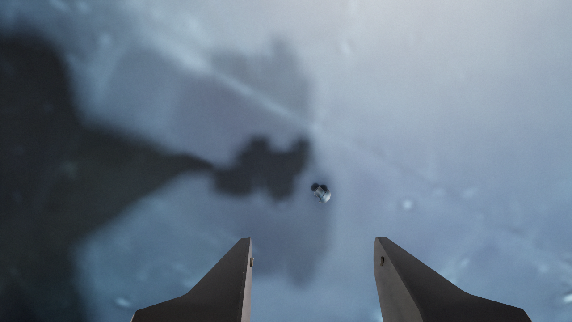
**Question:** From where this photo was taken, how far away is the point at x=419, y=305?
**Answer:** 0.068 meters.

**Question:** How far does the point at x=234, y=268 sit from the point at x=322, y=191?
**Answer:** 0.075 meters.

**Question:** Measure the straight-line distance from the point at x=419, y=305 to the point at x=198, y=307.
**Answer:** 0.026 meters.

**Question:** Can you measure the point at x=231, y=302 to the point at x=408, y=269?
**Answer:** 0.027 meters.

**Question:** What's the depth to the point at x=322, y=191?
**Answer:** 0.154 meters.

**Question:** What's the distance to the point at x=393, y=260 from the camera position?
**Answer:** 0.086 meters.

